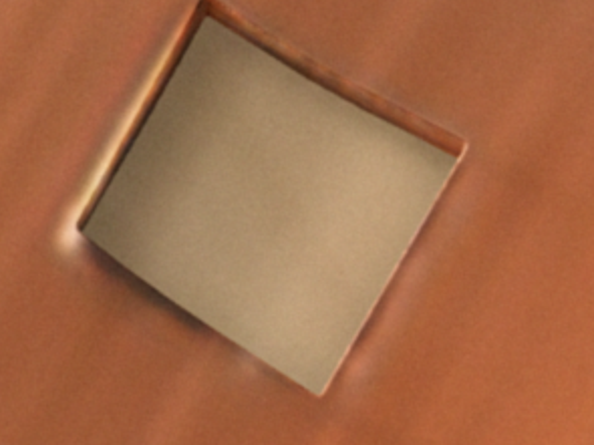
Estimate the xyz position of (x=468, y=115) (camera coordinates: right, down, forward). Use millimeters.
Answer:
(20, -12, 451)

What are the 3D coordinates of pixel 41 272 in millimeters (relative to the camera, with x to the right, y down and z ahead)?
(-29, 6, 447)

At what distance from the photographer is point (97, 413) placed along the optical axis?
17.45 inches

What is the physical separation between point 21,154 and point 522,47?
0.193 ft

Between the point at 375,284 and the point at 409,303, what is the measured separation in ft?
0.036

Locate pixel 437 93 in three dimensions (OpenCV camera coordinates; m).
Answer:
(0.016, -0.015, 0.451)

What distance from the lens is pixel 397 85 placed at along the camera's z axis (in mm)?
451

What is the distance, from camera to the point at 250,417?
44.3cm

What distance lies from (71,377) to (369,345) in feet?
0.111

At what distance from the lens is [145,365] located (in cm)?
44.4

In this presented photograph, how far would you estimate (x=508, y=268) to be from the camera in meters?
0.447

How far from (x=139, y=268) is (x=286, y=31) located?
0.033 metres

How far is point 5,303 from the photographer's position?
1.463 feet

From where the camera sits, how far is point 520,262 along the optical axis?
1.467 ft

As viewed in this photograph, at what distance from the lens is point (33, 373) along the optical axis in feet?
1.457

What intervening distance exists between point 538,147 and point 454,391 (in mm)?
30

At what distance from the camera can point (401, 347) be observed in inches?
17.52
